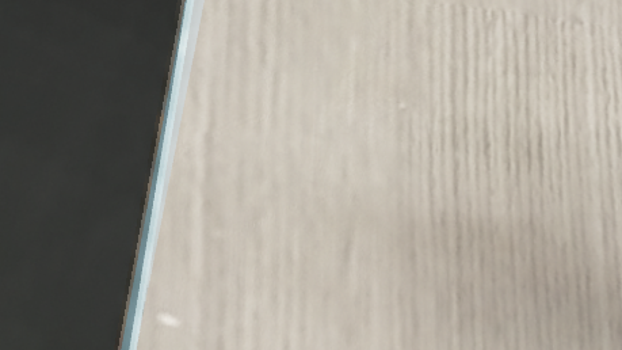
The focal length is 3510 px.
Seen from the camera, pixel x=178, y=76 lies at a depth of 38.3cm.
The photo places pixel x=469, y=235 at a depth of 73.9cm.
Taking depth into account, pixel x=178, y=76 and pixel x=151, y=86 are 0.5cm apart.
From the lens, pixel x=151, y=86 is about 37.8cm away.
